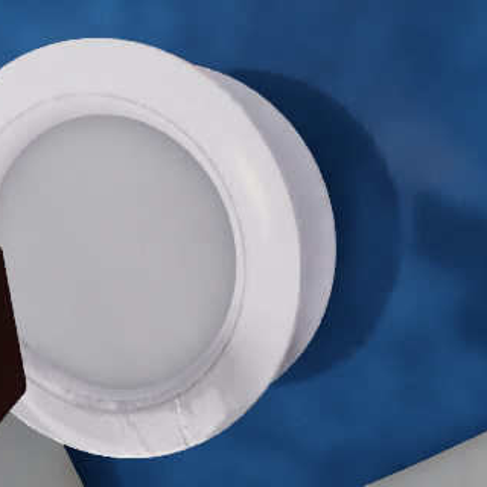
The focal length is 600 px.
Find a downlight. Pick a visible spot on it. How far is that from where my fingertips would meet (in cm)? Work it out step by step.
Where the fingertips would meet: pixel (322, 322), depth ≈ 7.7 cm
Downlight: pixel (200, 233), depth ≈ 17.0 cm
Forward = object depth - fingertip depth = 17.0 - 7.7 = 9.3 cm
Right of the fingertips ≈ -3.3 cm
Down from the fingertips ≈ -1.3 cm
Distance = sqrt(forward^2 + right^2 + down^2) = sqrt(9.3^2 + (-3.3)^2 + (-1.3)^2) = 10.0 cm
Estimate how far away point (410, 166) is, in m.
0.22
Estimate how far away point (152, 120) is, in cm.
16.4
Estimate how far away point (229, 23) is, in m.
0.23
